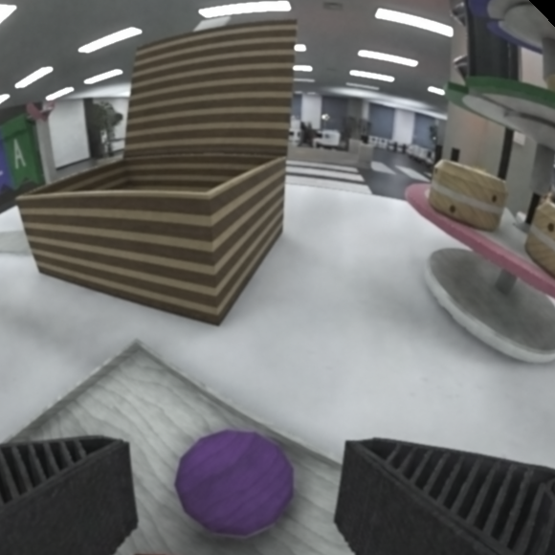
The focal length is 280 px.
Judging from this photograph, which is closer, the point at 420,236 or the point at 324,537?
the point at 324,537

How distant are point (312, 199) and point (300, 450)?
1.155 feet

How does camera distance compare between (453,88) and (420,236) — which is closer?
(453,88)

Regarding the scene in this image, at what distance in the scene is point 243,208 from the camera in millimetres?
158

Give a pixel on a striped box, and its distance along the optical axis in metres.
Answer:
[167,247], 0.135 metres

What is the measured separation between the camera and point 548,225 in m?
0.09

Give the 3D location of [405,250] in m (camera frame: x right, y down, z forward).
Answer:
(0.131, -0.029, 0.265)

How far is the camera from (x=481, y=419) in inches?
4.06

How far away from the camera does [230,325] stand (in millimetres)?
157

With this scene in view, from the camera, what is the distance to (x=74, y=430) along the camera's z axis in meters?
0.08

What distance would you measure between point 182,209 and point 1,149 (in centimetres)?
30.4

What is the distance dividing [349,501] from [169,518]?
0.208 ft

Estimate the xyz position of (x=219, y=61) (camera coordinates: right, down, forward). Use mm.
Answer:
(-52, -221, 220)

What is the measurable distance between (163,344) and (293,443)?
0.290ft

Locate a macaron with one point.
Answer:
[230, 499]

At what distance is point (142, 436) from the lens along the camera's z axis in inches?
3.51

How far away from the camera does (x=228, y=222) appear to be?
140 millimetres

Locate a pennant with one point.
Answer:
(22, 156)

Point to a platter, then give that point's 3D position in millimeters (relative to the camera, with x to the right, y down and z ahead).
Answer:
(477, 93), at (141, -127, 128)

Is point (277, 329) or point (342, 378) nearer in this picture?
point (342, 378)

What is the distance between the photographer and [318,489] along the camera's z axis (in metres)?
0.08
